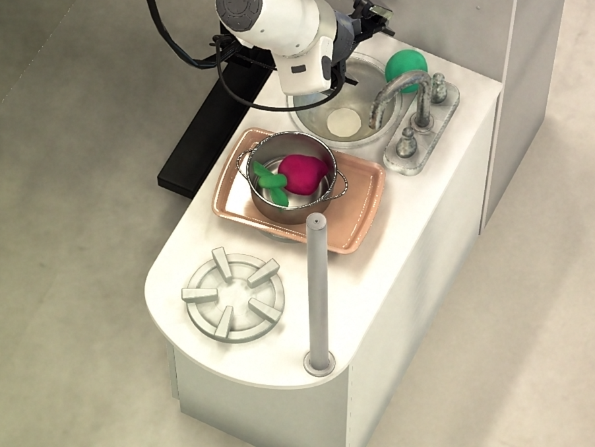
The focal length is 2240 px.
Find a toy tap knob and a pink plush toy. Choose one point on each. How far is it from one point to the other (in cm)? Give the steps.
Toy tap knob: at (409, 146), depth ~ 308.8 cm
Pink plush toy: at (305, 175), depth ~ 302.8 cm
Difference across the image ~ 14.8 cm
Depth difference = 308.8 - 302.8 = 6.0 cm
Distance = sqrt(difference across the image**2 + depth difference**2) = sqrt(14.8**2 + 6.0**2) = 16.0 cm
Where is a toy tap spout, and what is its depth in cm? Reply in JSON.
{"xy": [398, 86], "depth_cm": 299.7}
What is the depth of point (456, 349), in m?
3.471
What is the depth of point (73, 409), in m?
3.414
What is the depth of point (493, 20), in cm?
308.1
